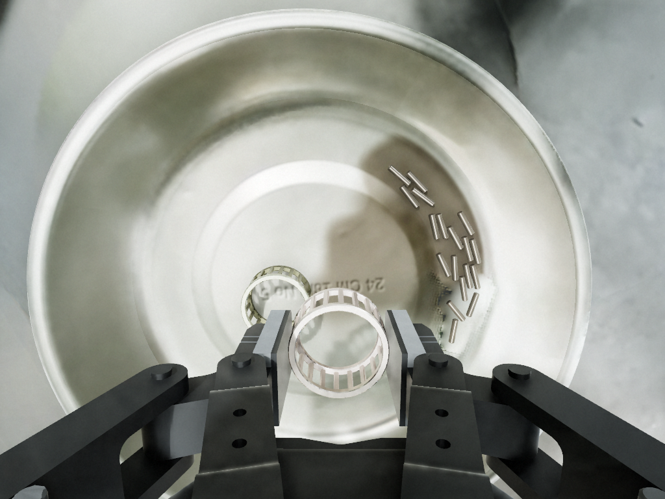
left or right of the jaws: the roller cage at (255, 280)
[A] right
[B] left
Answer: [B]
Along the gripper's forward direction, how far do the fingertips have left to the roller cage at (255, 280)? Measure in inches. Roughly is fine.
Answer: 2 inches
